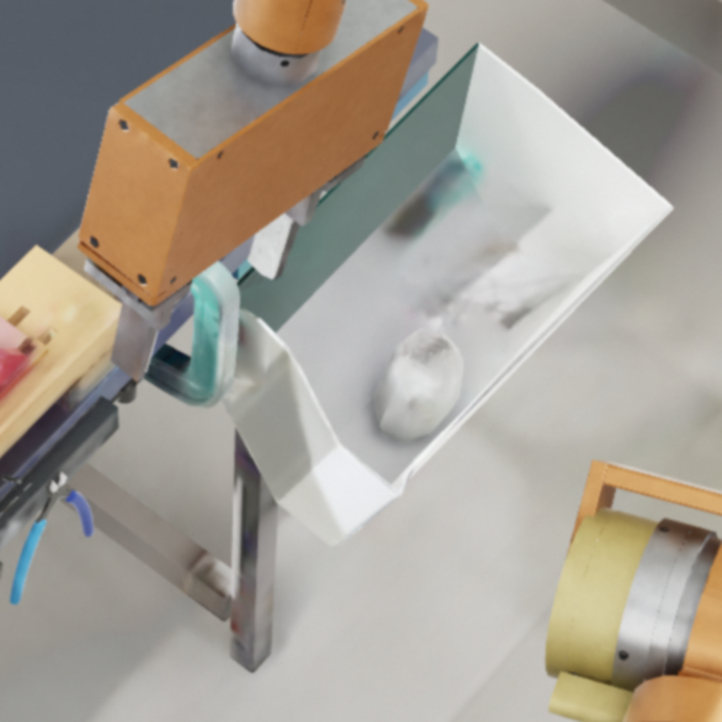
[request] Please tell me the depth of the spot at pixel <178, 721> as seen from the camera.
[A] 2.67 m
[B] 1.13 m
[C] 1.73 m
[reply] A
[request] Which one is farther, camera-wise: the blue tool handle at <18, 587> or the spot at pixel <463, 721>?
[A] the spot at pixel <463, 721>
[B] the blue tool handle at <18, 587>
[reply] A
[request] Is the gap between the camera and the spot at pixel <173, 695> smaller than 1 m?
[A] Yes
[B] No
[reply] B
